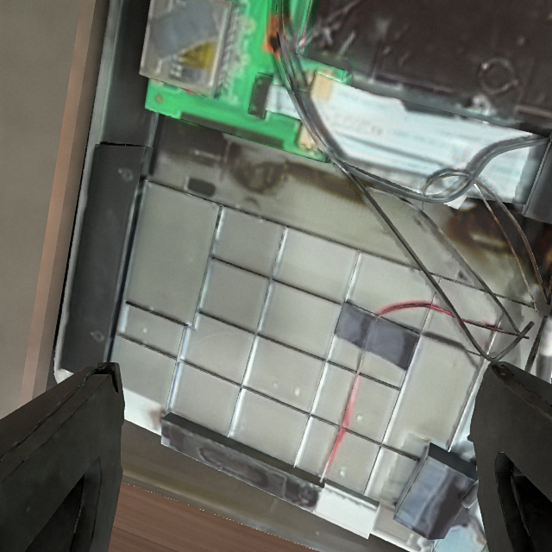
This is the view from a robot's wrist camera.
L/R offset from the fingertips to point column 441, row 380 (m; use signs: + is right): 0.047
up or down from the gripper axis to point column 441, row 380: down
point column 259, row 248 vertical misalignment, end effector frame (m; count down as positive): 0.026
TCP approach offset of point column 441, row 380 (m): 0.065
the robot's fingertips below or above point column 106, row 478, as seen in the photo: above
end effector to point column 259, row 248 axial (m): 0.097
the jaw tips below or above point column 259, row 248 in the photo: below
